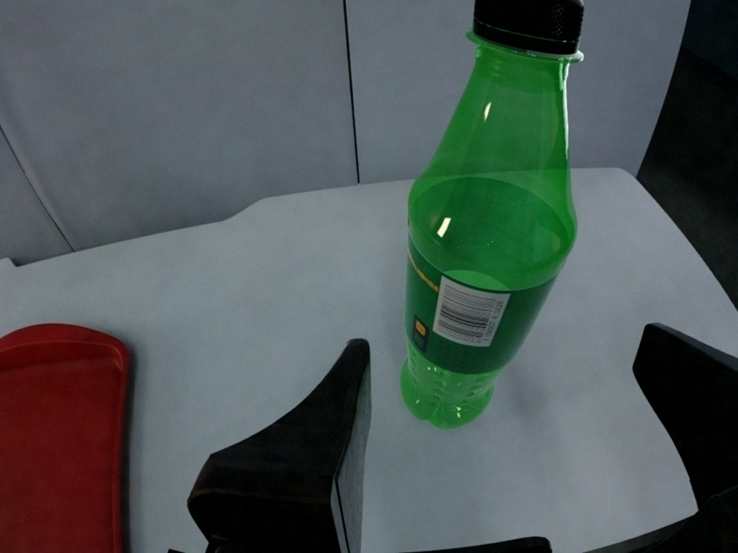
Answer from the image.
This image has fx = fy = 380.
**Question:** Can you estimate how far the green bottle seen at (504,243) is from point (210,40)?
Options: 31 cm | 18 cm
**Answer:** 31 cm

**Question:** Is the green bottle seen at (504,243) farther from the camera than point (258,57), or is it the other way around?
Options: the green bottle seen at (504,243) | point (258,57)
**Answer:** point (258,57)

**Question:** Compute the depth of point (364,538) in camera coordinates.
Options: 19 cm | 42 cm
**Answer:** 19 cm

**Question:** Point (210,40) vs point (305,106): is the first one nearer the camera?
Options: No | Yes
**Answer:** Yes

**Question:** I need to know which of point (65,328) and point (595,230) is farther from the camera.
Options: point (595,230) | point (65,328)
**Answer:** point (595,230)

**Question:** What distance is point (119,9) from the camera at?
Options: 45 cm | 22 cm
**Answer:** 22 cm

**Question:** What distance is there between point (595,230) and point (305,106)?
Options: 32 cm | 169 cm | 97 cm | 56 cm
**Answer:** 32 cm

